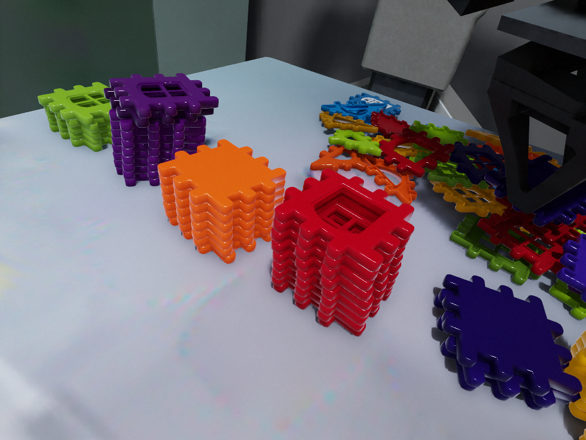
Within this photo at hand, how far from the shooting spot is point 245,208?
16.9 cm

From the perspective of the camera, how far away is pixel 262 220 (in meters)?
0.19

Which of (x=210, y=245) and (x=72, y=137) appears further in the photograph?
(x=72, y=137)

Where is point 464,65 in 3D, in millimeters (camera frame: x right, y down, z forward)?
(728, -653, 1441)

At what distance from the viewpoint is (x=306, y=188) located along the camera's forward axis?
0.539ft

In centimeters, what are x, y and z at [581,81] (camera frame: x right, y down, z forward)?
(12.6, -6.1, 14.9)

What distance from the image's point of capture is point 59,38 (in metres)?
0.66

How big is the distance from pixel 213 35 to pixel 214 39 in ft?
0.05

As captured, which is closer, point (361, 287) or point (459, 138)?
point (361, 287)

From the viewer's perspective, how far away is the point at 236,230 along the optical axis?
180 millimetres

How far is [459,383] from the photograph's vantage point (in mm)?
147

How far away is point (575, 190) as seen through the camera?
0.21m

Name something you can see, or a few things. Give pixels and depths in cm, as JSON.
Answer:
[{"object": "red tile", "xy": [303, 256], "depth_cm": 14.3}]

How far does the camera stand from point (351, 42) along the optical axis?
5.333 ft

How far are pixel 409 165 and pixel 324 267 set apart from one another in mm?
168

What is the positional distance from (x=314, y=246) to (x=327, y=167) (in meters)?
0.14

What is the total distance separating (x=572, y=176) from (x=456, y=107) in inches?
31.79

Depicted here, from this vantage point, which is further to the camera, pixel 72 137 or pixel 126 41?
pixel 126 41
